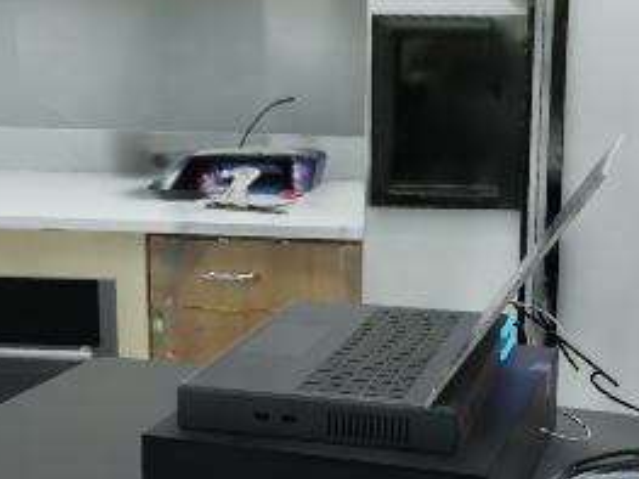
| depth to point (628, 205) | 2.27 metres |
| depth to the laptop @ (348, 365) | 1.14 metres |
| 3D dist the laptop @ (348, 365) to point (526, 166) | 1.21 metres |
| camera range to point (526, 166) | 2.28 metres |
| point (594, 144) camera range | 2.26 metres |
| additional distance point (496, 144) beyond point (258, 431) | 1.21 metres |
